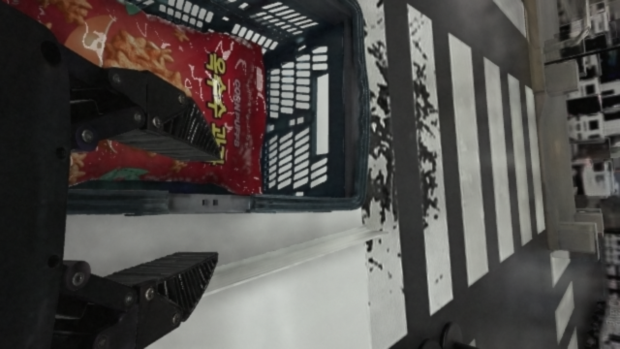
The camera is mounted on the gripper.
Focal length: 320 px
Prompt: Estimate the camera's range to the dark blue crate at (343,33). Answer in a sentence.
Response: It's 323 mm away.

Prompt: Let me know the depth of the white strip at (248,272). Answer in a sentence.
Response: The camera is 358 mm from the white strip at (248,272).

Prompt: Say the depth of the point at (389,168). Tell me briefly.
Response: Close to 2027 mm.

Prompt: Depth to the point at (365,341), please. Tell me briefly.
Response: Maybe 542 mm.

Prompt: What's the additional depth of the point at (394,273) compared with the point at (137,123)? Tell me briefly.
Response: Around 1869 mm, I think.

Prompt: Tell me how far into the scene the point at (305,306) sits, measured from the camera. Tell me briefly.
Response: Roughly 453 mm from the viewpoint.

Prompt: How much farther than the point at (176,258) is the point at (161,28) from the camera? Answer in a sentence.
Response: It's 97 mm deeper.

